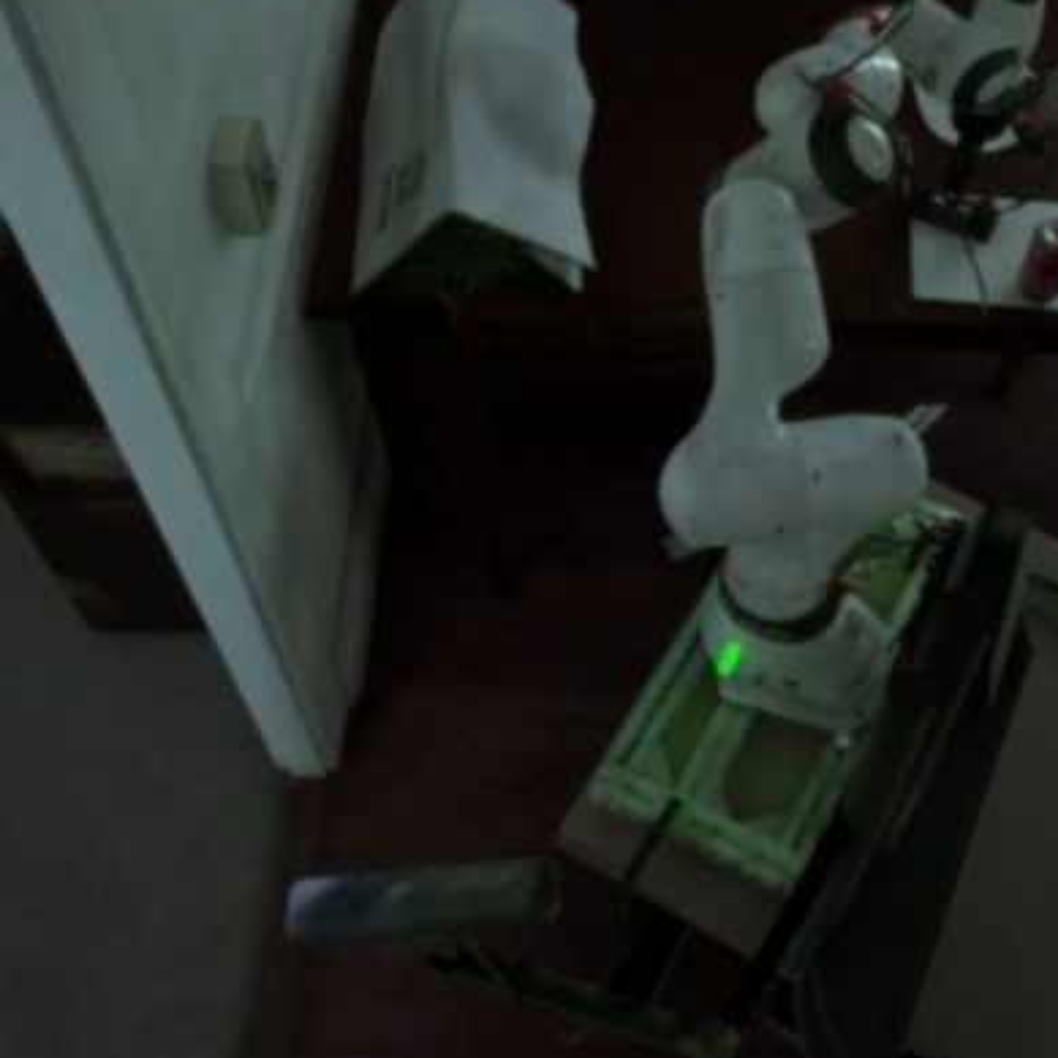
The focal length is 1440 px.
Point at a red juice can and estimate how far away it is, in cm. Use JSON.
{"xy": [1045, 281], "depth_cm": 196.7}
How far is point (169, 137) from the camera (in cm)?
140.4
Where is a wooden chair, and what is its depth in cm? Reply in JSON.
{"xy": [626, 401], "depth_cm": 205.4}
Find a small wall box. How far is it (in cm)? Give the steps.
Location: (237, 208)
Endpoints: (227, 116), (257, 239)
Size in pixels = √((257 - 227)² + (239 - 116)²) = 127 px
Physical size ≈ 13.7 cm
Depth = focal length · physical size / size in pixels = 1440 · 13.7 / 127 = 155.3 cm
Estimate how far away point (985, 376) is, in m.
2.887
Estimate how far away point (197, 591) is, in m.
1.815
